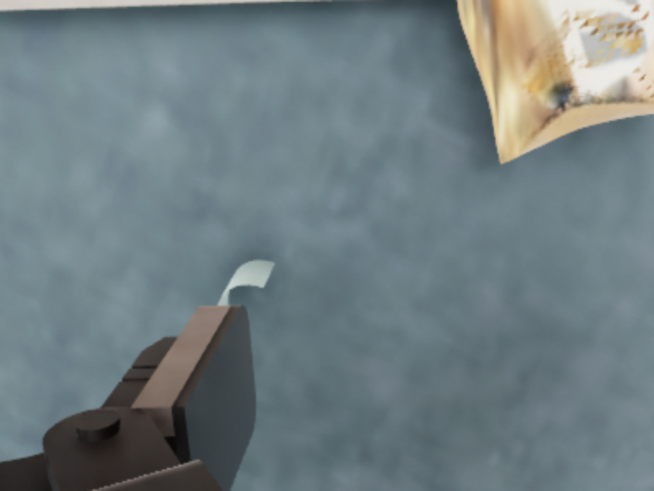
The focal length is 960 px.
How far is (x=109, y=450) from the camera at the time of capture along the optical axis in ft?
0.35

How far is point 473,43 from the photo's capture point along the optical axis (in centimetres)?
21.3

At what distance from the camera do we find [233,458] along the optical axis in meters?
0.14

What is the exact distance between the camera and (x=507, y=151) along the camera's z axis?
214 mm

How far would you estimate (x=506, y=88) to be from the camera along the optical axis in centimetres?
20.2

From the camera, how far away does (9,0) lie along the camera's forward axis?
232mm

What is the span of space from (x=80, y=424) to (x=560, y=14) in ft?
0.41

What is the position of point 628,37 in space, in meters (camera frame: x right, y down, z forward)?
(0.060, -0.042, 0.188)

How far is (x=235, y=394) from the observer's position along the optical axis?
0.477 ft

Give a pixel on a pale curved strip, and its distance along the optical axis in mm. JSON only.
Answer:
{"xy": [253, 276], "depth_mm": 248}

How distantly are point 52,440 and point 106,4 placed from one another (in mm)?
143

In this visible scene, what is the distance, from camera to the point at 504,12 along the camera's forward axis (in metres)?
0.19

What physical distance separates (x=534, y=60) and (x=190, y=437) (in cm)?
11.3

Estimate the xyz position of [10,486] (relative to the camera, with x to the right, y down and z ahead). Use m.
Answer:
(-0.035, 0.027, 0.112)
